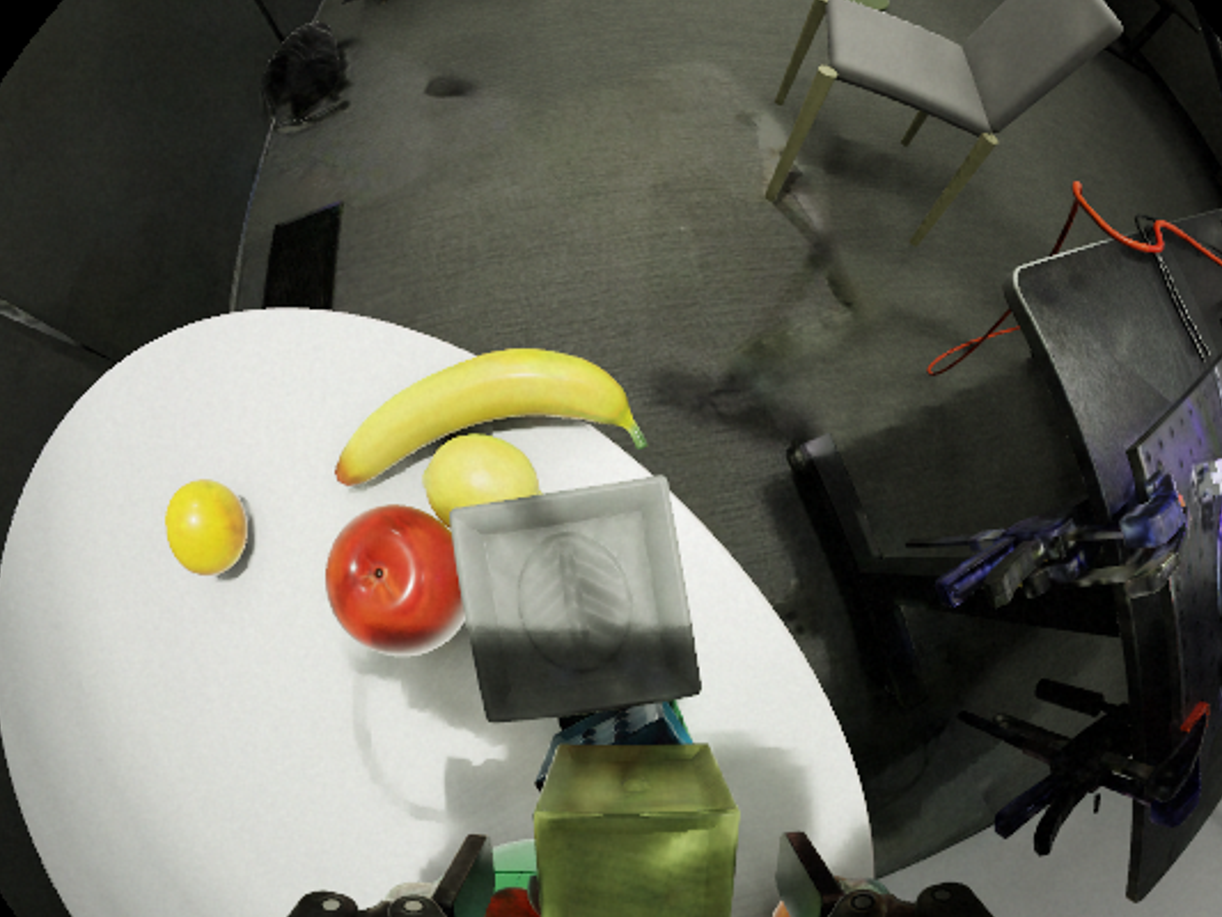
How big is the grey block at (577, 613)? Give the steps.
True span ~ 5.4 cm
Edge pixels: (557, 490), (593, 712)
Span in pixels = sqrt((593 - 557)**2 + (712 - 490)**2) = 225 px
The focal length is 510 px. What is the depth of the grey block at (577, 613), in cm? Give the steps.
Distance from the camera = focal length * true span / span in pixels = 510 * 5.4 / 225 = 12.2 cm
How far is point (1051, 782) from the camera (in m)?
0.285
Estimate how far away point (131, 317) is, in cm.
68.7
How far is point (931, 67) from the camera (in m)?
0.708
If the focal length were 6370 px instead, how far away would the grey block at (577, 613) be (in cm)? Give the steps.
Distance from the camera = focal length * true span / span in pixels = 6370 * 5.4 / 225 = 152.9 cm
